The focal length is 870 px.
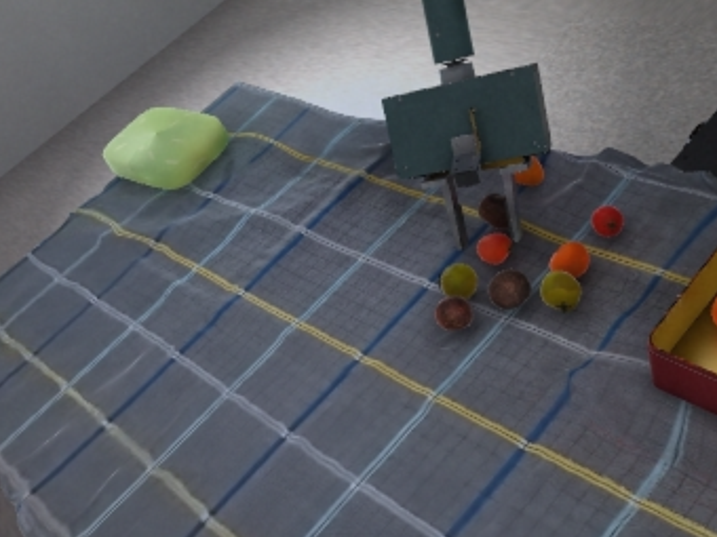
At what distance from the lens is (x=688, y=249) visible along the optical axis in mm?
845

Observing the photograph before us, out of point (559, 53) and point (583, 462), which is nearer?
point (583, 462)

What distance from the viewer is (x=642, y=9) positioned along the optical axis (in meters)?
2.303

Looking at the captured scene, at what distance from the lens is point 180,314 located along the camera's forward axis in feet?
3.459

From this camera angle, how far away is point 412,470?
2.538ft

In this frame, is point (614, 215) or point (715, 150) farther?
point (715, 150)

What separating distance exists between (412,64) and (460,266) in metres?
1.748

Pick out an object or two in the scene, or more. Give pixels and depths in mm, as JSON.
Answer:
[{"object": "light green rounded block", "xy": [152, 137], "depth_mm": 1302}, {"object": "green tomato", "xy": [464, 276], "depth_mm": 880}]

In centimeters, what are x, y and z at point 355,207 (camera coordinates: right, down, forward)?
(-0.4, -7.6, 108.5)

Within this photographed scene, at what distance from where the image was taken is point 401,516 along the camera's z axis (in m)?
0.743

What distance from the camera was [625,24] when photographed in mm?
2282

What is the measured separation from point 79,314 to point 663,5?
1.780m

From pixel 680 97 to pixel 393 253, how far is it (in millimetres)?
1262

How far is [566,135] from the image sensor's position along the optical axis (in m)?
2.042

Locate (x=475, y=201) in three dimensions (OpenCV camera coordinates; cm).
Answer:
(13.4, -7.7, 100.9)

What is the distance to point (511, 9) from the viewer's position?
2.550m

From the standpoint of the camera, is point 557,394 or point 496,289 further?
point 496,289

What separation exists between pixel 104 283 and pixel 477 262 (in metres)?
0.525
